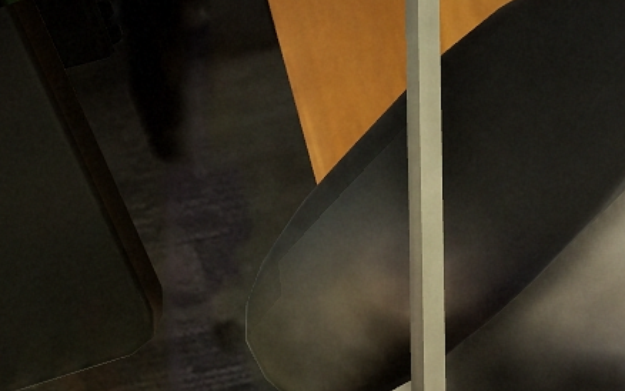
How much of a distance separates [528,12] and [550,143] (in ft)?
0.069

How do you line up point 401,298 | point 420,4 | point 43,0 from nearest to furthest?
point 420,4
point 401,298
point 43,0

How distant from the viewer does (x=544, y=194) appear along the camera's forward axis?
0.135 meters

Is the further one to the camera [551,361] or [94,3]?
[94,3]

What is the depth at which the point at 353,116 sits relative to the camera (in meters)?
0.382

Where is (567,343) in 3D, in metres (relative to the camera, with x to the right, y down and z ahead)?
(0.045, 0.026, 0.150)

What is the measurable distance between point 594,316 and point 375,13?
0.236 m

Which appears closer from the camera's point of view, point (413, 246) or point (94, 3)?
point (413, 246)

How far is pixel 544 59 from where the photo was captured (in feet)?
0.438

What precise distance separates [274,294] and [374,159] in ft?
0.102

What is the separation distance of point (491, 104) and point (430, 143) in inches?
0.91

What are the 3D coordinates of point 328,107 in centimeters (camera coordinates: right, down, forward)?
(0.7, -3.8, 38.1)

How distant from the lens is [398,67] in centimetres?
37.1

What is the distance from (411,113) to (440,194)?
20 millimetres

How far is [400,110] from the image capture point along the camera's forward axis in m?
0.148

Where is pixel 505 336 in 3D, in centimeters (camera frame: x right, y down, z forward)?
(3.5, 2.5, 15.5)

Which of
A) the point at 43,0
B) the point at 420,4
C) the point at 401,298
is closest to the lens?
the point at 420,4

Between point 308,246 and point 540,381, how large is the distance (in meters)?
0.048

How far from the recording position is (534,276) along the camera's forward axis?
0.476ft

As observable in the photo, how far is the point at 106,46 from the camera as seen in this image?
103.0 centimetres

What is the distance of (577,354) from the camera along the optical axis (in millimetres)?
150

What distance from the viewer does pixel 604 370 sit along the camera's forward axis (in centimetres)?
14.8

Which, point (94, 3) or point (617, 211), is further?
point (94, 3)
